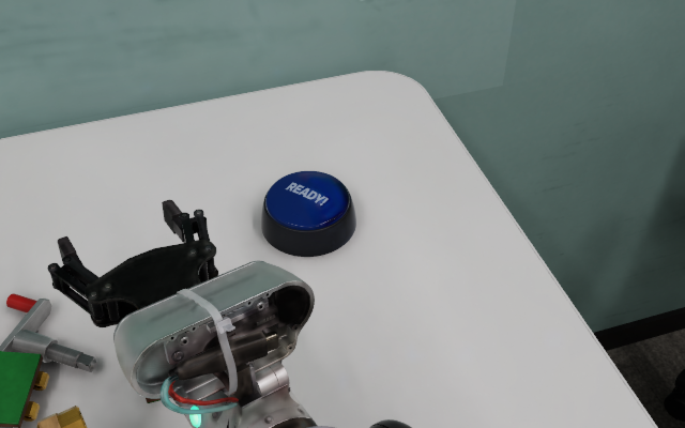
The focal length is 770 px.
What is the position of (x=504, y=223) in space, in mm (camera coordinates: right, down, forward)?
(150, 8, 710)

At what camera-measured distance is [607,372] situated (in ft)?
1.940

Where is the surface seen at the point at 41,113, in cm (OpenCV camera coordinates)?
(-31.6, -10.5, 80.3)

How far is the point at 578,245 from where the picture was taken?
126.1 centimetres

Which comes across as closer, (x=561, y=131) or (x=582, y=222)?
(x=561, y=131)

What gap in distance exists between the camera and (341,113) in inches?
32.78

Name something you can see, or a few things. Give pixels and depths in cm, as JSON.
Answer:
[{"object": "blue button", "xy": [300, 199], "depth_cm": 68.0}, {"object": "crank", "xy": [42, 308], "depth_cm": 62.3}]

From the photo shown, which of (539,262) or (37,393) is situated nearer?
(37,393)

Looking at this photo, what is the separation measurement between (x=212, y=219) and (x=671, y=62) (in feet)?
2.252

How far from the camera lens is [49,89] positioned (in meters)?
0.787

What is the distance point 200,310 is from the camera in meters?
0.361

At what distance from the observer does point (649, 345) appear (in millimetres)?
1523

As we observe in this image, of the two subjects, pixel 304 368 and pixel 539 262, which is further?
pixel 539 262

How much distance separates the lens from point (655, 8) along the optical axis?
37.98 inches

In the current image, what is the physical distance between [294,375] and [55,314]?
0.693 feet

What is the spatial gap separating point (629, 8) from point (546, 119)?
0.571ft

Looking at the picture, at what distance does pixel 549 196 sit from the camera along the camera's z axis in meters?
1.152

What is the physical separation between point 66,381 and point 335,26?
0.466 meters
